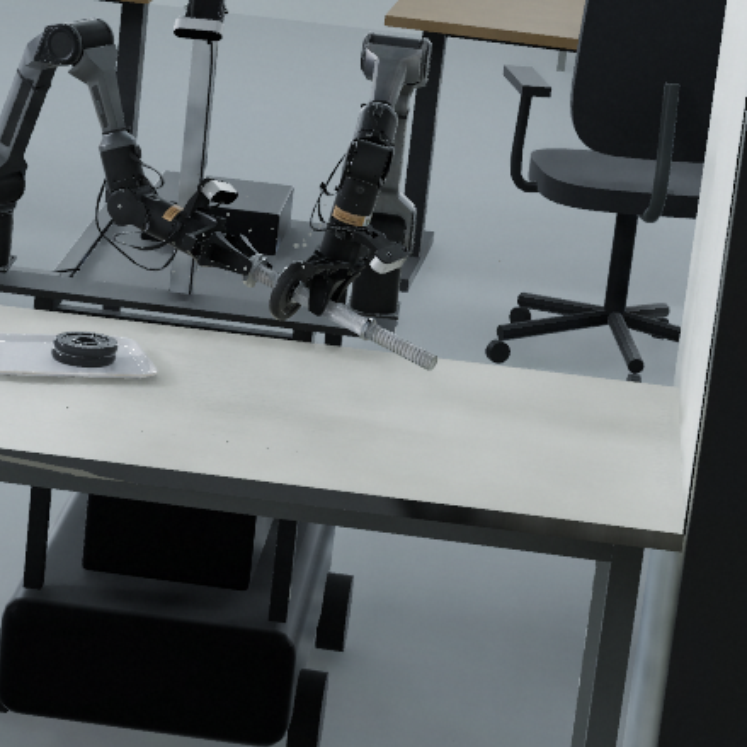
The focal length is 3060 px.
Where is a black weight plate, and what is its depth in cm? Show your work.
Pixel: (74, 346)
Endpoints: (54, 344), (116, 344)
Apparent size = 116 - 54 = 62 px
Actual size ≈ 9.0 cm
Depth = focal length · actual size / apparent size = 3060 · 9.0 / 62 = 444.2 cm
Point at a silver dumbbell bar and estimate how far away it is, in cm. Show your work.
Pixel: (361, 329)
Endpoints: (325, 308), (437, 364)
Apparent size = √((437 - 325)² + (364 - 308)²) = 125 px
Actual size ≈ 18.7 cm
Depth = focal length · actual size / apparent size = 3060 · 18.7 / 125 = 457.8 cm
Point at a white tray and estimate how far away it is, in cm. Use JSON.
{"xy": [5, 346], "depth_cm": 444.5}
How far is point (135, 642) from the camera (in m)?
4.86
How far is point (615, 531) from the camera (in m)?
3.93
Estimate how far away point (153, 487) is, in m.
4.04
